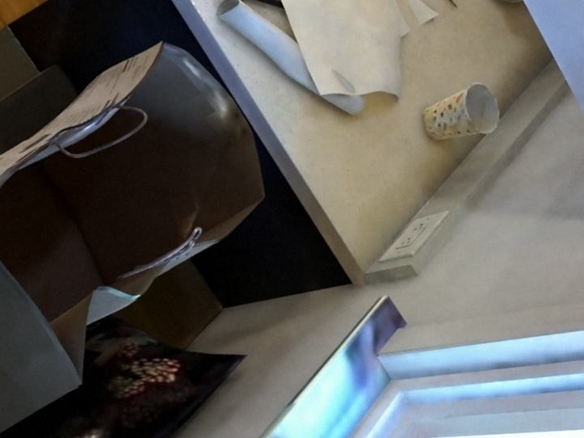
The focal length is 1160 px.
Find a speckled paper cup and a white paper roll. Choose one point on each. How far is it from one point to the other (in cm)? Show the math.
Speckled paper cup: at (464, 105), depth ≈ 192.9 cm
White paper roll: at (237, 13), depth ≈ 172.0 cm
Offset across the image ≈ 37.8 cm
Depth offset = 192.9 - 172.0 = 20.9 cm
Distance = √(offset across the image² + depth offset²) = √(37.8² + 20.9²) = 43.2 cm
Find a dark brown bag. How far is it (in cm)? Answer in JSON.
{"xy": [103, 227], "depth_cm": 193.0}
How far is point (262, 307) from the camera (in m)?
2.056
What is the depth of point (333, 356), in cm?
155.7
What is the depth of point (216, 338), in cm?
204.8
